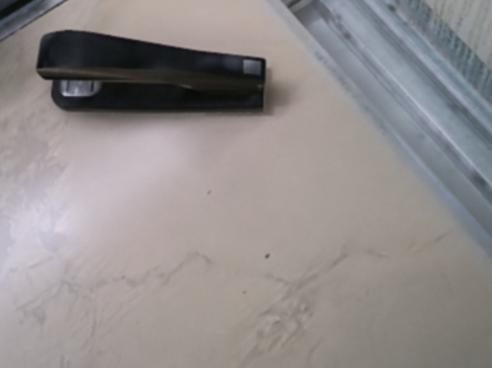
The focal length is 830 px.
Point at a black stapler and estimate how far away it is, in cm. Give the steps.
Pixel: (81, 67)
Edges: (36, 70), (265, 76)
Apparent size = sqrt((265 - 36)**2 + (76 - 70)**2) = 229 px
Physical size ~ 15.1 cm
Depth = focal length * physical size / apparent size = 830 * 15.1 / 229 = 54.7 cm
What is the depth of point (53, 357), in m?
0.520
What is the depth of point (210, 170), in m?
0.555
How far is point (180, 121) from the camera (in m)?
0.575
